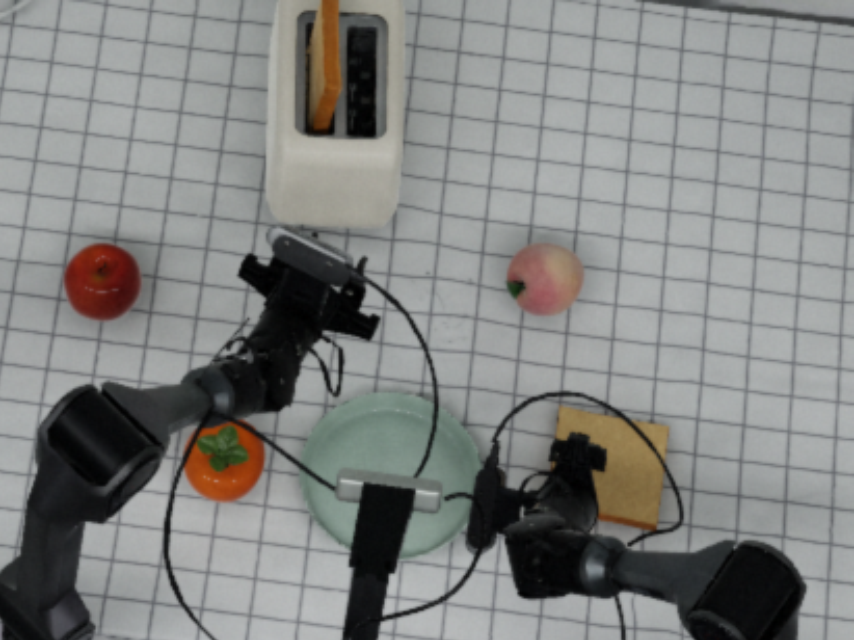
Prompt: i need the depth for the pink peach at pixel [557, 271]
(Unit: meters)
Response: 3.73 m.

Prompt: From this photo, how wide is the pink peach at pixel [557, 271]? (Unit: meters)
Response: 0.08 m.

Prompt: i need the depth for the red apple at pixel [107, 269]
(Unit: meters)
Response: 3.70 m.

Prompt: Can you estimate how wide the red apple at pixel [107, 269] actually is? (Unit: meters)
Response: 0.08 m.

